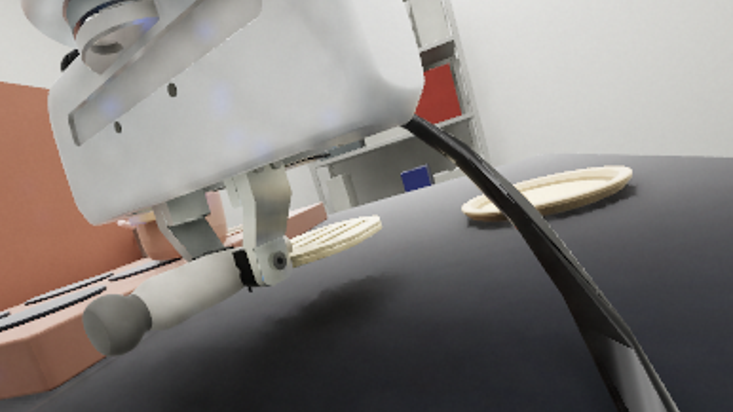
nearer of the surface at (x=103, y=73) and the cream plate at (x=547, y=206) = surface at (x=103, y=73)
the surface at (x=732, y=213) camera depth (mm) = 188
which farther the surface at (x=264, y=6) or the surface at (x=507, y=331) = surface at (x=507, y=331)
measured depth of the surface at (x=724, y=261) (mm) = 144
